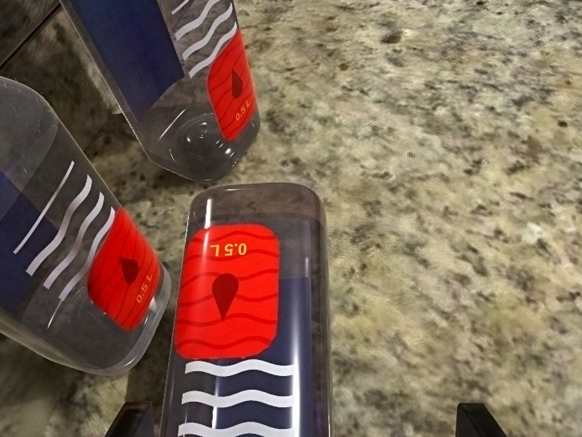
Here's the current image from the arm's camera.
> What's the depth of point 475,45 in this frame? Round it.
About 32 cm from the camera.
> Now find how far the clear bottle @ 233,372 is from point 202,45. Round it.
It's about 14 cm.
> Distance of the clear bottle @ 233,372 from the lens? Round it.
The clear bottle @ 233,372 sits about 17 cm away.
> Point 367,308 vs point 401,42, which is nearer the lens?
Point 367,308, I think.
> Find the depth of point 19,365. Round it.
Maybe 24 cm.
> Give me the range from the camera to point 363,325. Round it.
Close to 23 cm.
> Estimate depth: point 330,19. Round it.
Approximately 35 cm.
